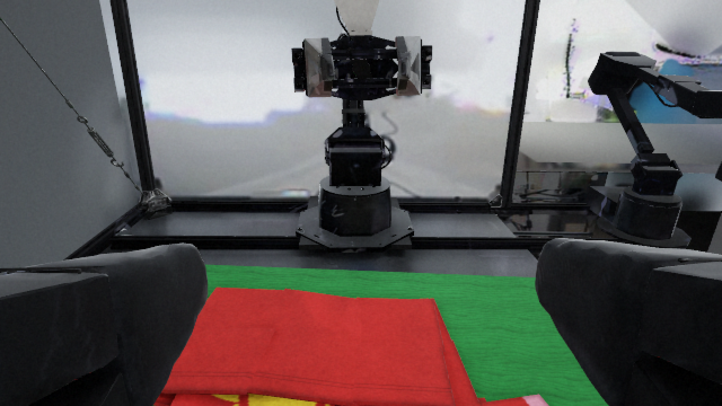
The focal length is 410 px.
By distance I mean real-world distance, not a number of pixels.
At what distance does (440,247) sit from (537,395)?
0.401 m

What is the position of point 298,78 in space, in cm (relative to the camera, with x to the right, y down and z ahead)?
(-6.7, -13.4, 44.6)

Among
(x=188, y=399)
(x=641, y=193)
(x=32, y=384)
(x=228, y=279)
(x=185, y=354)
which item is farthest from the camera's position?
(x=641, y=193)

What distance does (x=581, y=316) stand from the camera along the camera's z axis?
0.205ft

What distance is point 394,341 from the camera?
0.376 m

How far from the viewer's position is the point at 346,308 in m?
0.417

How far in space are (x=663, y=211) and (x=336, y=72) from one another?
0.616 metres

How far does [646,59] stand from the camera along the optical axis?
80.1cm

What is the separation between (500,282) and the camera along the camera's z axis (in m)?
0.488

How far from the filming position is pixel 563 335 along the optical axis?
2.68 inches

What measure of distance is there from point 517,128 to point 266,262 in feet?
1.744

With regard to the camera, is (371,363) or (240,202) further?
(240,202)

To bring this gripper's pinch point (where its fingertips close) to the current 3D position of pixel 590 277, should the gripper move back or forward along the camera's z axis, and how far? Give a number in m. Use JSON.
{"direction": "back", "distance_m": 0.016}

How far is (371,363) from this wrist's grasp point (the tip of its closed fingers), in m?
0.298

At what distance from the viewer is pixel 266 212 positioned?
2.806 feet

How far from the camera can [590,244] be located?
64 mm

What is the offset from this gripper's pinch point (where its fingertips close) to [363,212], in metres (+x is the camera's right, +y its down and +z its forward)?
(0.002, 0.006, 0.600)

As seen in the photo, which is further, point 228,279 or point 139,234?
point 139,234

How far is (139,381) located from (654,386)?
6.4 centimetres

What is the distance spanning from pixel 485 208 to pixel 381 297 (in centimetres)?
48.1

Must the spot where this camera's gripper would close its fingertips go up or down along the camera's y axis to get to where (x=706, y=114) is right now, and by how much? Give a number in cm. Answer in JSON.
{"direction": "up", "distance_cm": 14.0}

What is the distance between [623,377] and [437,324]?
14.16 inches

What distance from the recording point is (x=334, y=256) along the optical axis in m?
0.687

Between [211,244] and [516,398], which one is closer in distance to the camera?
[516,398]

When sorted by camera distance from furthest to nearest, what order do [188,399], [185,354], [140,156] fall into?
[140,156], [185,354], [188,399]

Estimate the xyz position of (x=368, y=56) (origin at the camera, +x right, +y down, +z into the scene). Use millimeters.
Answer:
(8, -157, 445)

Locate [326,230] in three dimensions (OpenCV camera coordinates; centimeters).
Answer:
(-5.9, 4.8, 71.2)
